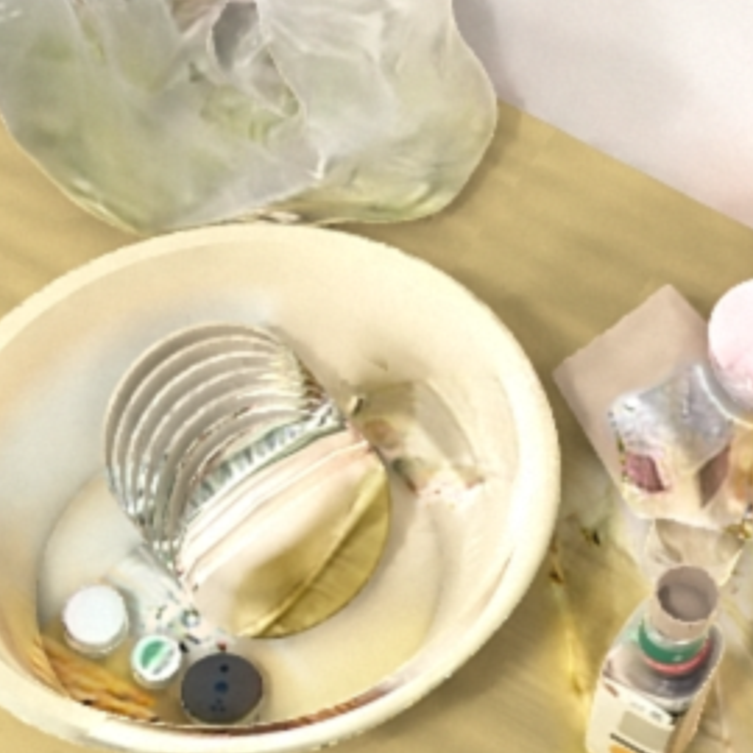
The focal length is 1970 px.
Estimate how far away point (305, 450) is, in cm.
116.4
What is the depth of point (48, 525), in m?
1.22
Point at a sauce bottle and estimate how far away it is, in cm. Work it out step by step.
Position in the image: (665, 687)
Edges: (608, 652), (708, 688)
Span in the image = √((708 - 608)² + (688 - 652)²) = 106 px
Actual span ≈ 6.1 cm
Distance from the camera = focal length · actual span / span in the image = 1970 · 6.1 / 106 = 113.4 cm
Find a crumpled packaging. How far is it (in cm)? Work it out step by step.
Position in the image: (693, 458)
Edges: (611, 326), (748, 540)
Span in the image = √((748 - 611)² + (540 - 326)²) = 254 px
Actual span ≈ 15.9 cm
Distance from the camera = focal length · actual span / span in the image = 1970 · 15.9 / 254 = 123.3 cm
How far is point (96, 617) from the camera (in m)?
1.17
